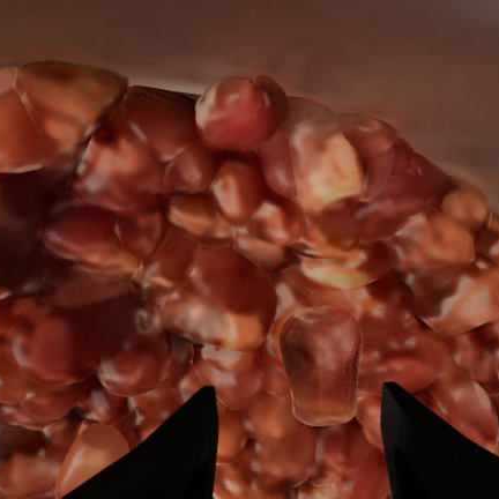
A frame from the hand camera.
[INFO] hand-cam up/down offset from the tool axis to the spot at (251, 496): Down: 5 cm.
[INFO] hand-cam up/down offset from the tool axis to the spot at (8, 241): Up: 4 cm.
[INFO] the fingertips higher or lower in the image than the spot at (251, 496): Higher.
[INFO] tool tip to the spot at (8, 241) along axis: 2 cm.
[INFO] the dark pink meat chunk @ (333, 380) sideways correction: Right: 1 cm.
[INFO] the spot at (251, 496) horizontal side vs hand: Left.
